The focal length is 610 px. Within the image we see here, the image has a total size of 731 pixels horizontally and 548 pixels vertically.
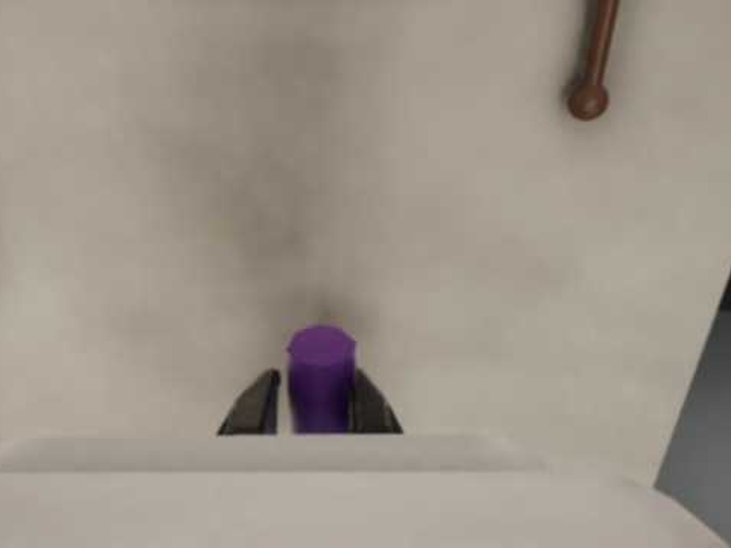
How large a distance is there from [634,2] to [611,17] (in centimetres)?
1.1

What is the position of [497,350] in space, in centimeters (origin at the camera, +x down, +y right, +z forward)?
(2.2, 3.7, 17.3)

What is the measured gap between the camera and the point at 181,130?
0.476ft

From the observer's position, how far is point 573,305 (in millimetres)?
167

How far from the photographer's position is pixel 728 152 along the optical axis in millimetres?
151

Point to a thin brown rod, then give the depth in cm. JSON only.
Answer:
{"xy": [585, 101], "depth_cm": 13.6}

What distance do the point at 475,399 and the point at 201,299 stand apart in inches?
3.32

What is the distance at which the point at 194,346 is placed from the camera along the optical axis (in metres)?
0.171

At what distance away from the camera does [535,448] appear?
0.188m

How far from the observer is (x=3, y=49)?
0.136 meters

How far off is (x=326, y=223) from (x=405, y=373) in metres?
0.051

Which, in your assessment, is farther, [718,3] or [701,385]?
[701,385]

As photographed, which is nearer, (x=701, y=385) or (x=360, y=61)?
(x=360, y=61)

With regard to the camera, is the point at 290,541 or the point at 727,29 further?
the point at 727,29

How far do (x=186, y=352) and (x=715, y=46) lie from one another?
152mm

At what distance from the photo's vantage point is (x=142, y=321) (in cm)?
16.7

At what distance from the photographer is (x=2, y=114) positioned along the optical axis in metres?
0.142

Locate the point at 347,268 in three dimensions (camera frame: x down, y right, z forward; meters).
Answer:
(-0.001, -0.005, 0.161)
